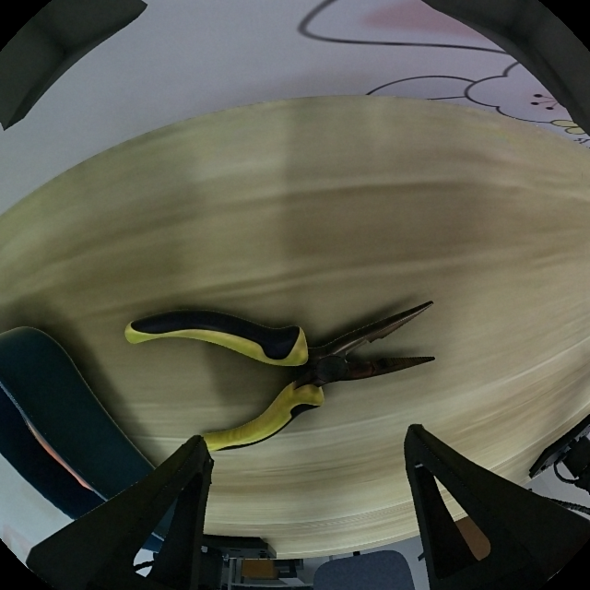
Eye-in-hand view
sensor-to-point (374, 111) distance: 0.091 m
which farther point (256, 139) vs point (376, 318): point (376, 318)
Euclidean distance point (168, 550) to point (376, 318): 0.135 m
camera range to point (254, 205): 0.104 m
